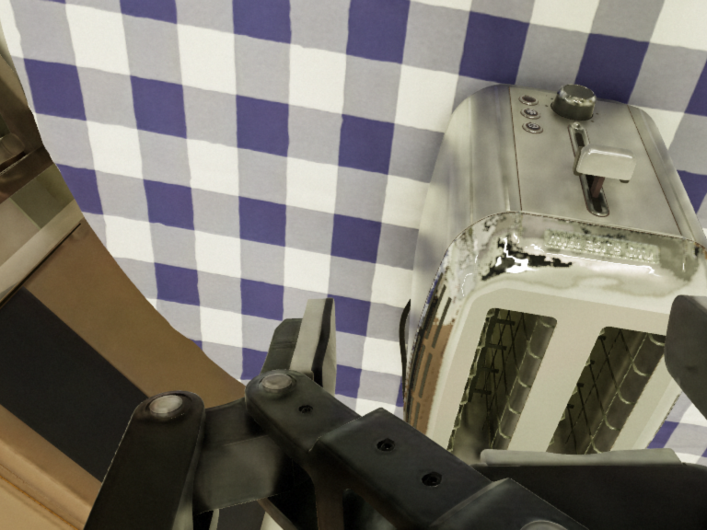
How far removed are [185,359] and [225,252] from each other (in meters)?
0.557

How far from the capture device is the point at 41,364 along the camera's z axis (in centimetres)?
82.1

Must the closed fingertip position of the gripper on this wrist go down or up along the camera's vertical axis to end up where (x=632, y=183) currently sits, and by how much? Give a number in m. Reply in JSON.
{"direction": "up", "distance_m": 0.056}

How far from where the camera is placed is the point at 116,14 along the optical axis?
43.5 centimetres

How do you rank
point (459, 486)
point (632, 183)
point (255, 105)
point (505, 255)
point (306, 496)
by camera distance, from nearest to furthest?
point (459, 486)
point (306, 496)
point (505, 255)
point (632, 183)
point (255, 105)

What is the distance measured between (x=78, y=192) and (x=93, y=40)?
0.136m

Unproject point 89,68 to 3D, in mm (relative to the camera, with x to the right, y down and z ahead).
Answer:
(-198, -148, 461)

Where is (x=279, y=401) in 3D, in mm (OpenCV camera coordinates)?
(-13, 24, 106)

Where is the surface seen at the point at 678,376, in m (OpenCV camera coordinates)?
(0.081, 0.028, 0.146)

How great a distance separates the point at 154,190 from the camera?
516 millimetres

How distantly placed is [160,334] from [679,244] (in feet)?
2.904

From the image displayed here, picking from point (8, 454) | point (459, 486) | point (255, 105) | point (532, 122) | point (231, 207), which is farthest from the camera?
point (8, 454)

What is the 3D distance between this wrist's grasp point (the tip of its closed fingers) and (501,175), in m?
0.169

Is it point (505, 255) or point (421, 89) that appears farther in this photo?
point (421, 89)

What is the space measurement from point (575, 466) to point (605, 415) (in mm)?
294

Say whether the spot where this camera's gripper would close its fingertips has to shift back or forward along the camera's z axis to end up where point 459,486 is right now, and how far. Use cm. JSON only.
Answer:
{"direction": "back", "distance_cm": 8.8}

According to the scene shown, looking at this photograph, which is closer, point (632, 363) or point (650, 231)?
point (650, 231)

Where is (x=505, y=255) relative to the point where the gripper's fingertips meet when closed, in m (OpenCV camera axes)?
(0.035, -0.016, 0.122)

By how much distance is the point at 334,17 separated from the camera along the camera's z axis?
16.29 inches

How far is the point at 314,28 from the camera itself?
0.420 metres

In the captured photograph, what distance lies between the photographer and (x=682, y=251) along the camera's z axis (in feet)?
0.936

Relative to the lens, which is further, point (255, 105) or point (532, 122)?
point (255, 105)

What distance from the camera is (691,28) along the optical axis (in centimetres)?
38.3

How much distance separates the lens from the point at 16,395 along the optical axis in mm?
776

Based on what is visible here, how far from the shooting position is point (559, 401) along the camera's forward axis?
0.333 m

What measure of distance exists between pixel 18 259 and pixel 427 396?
949 mm

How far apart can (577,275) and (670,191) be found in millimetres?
85
